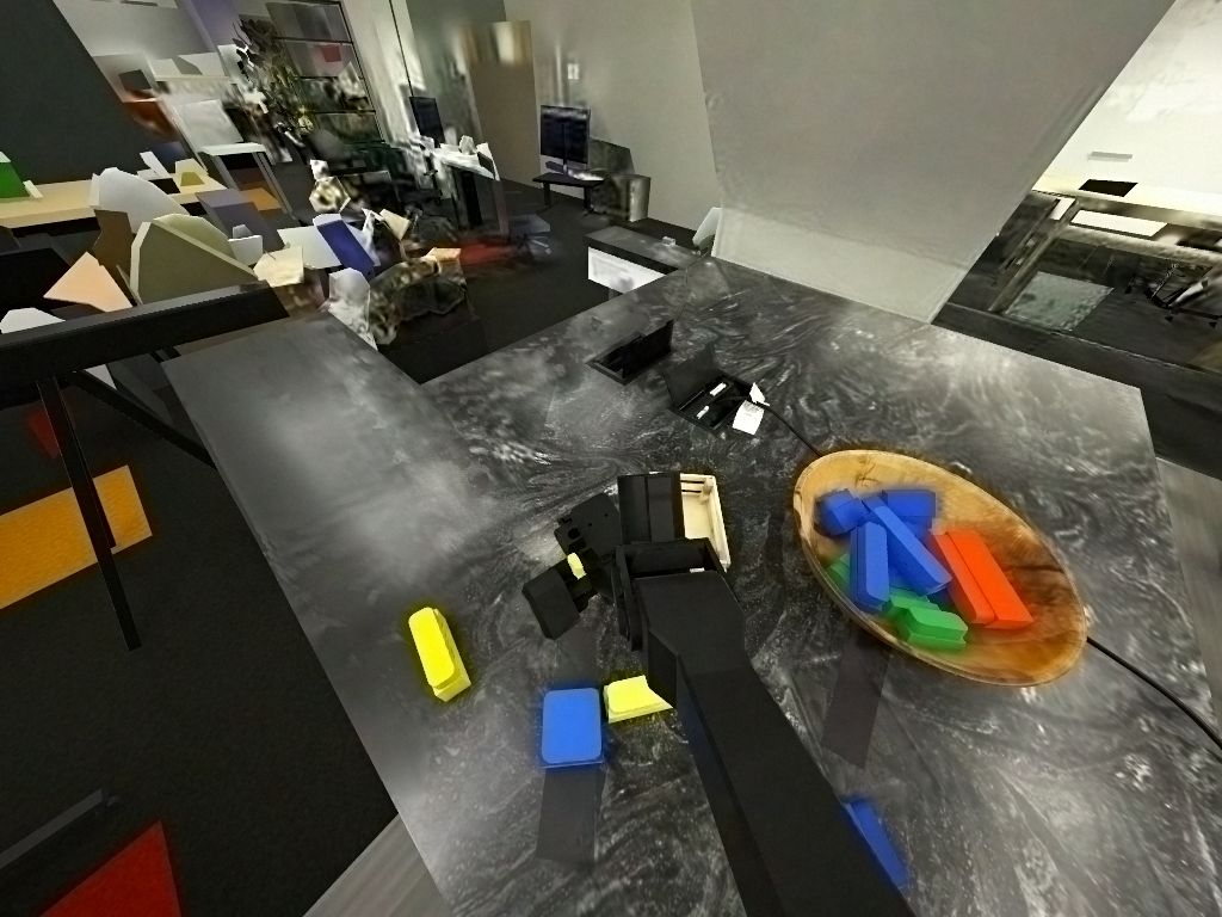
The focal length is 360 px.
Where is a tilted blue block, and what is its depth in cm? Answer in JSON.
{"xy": [901, 548], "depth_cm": 52.0}
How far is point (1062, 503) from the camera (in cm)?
67.5
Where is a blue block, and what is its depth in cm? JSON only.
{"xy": [581, 711], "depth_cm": 38.3}
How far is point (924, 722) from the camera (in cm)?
43.6
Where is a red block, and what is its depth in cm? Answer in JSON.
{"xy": [974, 597], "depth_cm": 47.5}
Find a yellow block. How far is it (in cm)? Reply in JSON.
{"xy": [442, 662], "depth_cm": 40.9}
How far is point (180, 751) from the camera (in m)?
1.128
